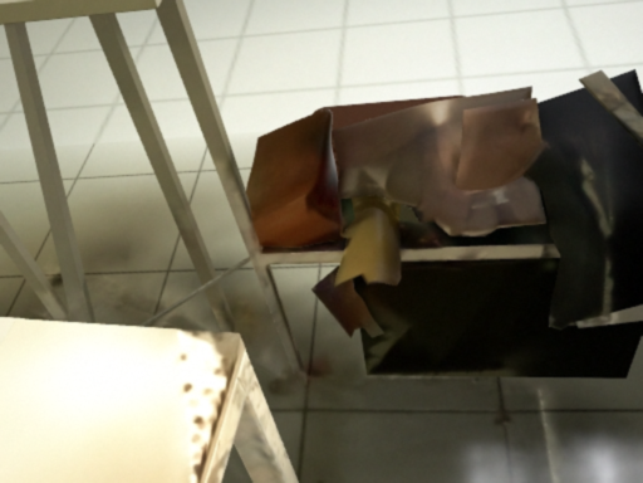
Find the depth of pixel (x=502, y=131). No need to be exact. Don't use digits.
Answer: one hundred two centimetres
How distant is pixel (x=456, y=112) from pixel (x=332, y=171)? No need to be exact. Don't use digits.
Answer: twenty-three centimetres
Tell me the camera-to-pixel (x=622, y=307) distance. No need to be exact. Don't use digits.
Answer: ninety-nine centimetres
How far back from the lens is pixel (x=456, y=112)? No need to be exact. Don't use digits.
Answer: one hundred eight centimetres
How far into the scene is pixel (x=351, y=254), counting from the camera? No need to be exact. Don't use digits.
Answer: one hundred five centimetres
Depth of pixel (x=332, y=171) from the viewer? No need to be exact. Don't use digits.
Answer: one hundred five centimetres
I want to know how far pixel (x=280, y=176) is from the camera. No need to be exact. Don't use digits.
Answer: one hundred one centimetres
